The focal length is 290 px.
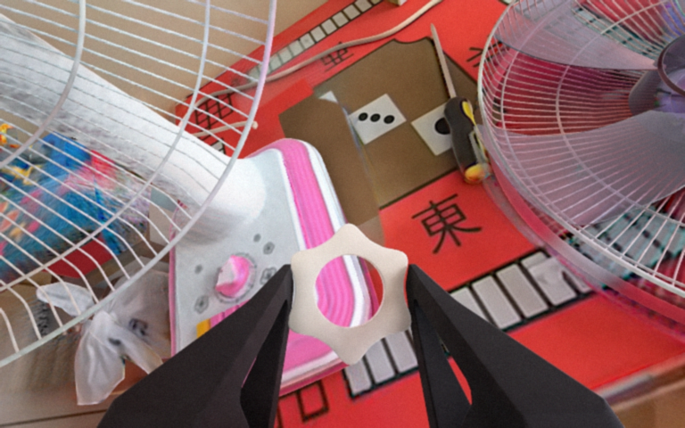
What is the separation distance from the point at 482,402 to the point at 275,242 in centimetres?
25.6

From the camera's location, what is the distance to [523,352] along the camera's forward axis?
6.8 cm

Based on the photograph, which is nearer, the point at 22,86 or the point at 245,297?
the point at 22,86

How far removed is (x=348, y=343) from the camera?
11.7cm

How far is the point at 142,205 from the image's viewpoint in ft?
1.84

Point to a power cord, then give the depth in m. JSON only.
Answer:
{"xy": [386, 35], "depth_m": 0.451}

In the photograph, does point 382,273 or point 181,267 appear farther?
point 181,267

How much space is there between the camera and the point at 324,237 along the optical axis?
29.6cm

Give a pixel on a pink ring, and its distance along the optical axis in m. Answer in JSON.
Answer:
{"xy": [610, 282], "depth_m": 0.223}

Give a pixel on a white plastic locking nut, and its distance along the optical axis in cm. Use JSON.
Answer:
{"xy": [348, 345], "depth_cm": 11.7}

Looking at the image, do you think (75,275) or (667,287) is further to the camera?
(75,275)

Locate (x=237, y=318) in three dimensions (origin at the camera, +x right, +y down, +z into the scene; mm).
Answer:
(-30, 30, 82)

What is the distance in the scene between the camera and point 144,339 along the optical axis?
18.52 inches

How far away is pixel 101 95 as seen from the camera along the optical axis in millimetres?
206

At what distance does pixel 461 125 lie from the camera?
0.31m

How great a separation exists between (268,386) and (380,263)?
62 mm

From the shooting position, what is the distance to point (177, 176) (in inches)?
10.98

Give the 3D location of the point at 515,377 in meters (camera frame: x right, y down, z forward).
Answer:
(0.036, 0.034, 0.061)

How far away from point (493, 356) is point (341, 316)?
0.647 ft

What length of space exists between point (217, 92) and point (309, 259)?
55.2cm
